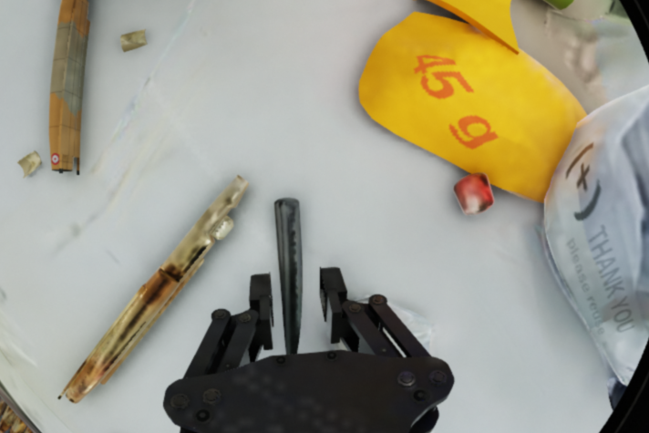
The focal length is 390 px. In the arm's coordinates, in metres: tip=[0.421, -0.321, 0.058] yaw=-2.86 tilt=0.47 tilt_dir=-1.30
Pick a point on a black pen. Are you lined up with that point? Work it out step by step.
Black pen: pixel (285, 252)
Where the gripper would land: (292, 269)
Gap right in the image ≈ -0.002 m
Gap up in the image ≈ 0.010 m
Image right, in the arm's axes = (cos(yaw), sin(yaw)) = (cos(-2.86), sin(-2.86)) = (-0.961, -0.278)
Image up, in the arm's axes = (-sin(yaw), cos(yaw)) = (0.278, -0.961)
Move = gap right × image right + gap up × image up = -0.002 × (-0.961, -0.278) + 0.010 × (0.278, -0.961) = (0.005, -0.009) m
New position = tip + move = (0.421, -0.321) + (0.005, -0.009) = (0.426, -0.330) m
Length of the move = √(0.005² + (-0.009)²) = 0.010 m
Lined up (within 0.02 m)? 0.010 < 0.02, so yes
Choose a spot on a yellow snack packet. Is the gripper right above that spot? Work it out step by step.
Yellow snack packet: pixel (484, 83)
Where the gripper would land: (292, 269)
Gap right in the image ≈ 0.109 m
Gap up in the image ≈ 0.086 m
Image right, in the arm's axes = (cos(yaw), sin(yaw)) = (cos(-2.86), sin(-2.86)) = (-0.961, -0.278)
Image up, in the arm's axes = (-sin(yaw), cos(yaw)) = (0.278, -0.961)
Move = gap right × image right + gap up × image up = 0.109 × (-0.961, -0.278) + 0.086 × (0.278, -0.961) = (-0.081, -0.113) m
New position = tip + move = (0.421, -0.321) + (-0.081, -0.113) = (0.340, -0.434) m
Length of the move = √((-0.081)² + (-0.113)²) = 0.139 m
Lined up (within 0.02 m)? 0.139 ≥ 0.02, so no
